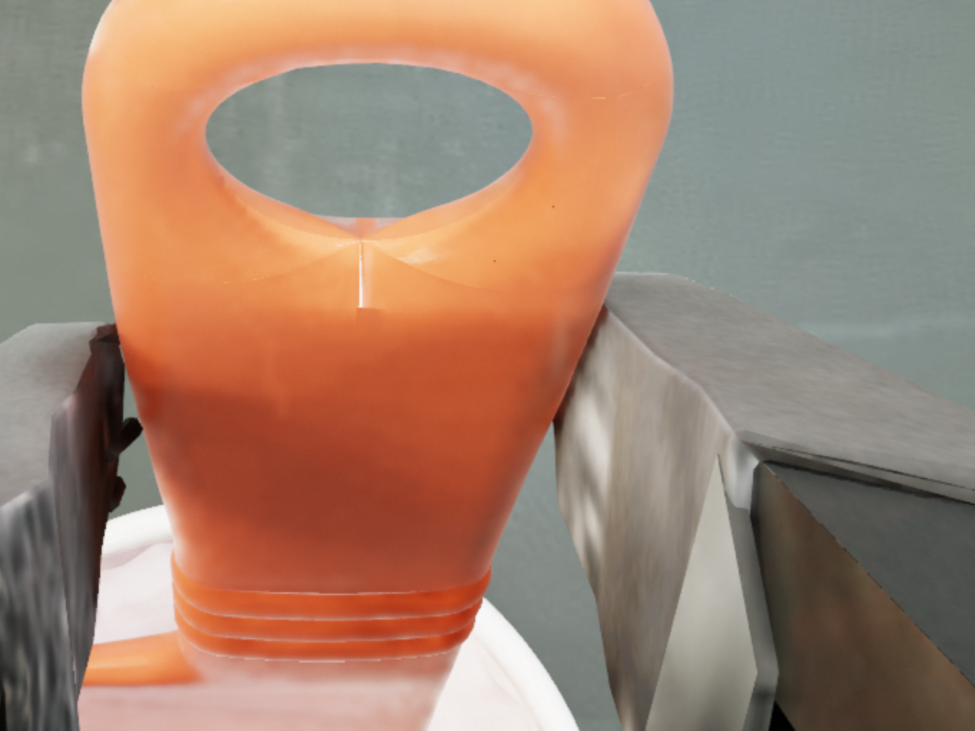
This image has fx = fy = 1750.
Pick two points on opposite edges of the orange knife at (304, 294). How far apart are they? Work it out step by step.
Physical size ~ 2.4 cm
Edge pixels: (110, 293), (605, 296)
Size in pixels = sqrt((605 - 110)**2 + (296 - 293)**2) = 495 px
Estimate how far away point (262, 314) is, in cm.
8.6
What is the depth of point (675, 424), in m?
0.08
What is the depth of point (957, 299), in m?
0.36
